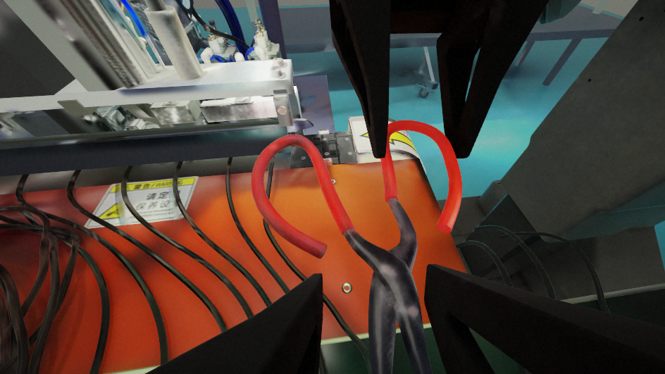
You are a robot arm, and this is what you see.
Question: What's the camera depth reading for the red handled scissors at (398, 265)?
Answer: roughly 3.0 inches

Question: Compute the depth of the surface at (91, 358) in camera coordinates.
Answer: roughly 5.5 inches

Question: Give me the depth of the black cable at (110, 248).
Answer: roughly 7.1 inches

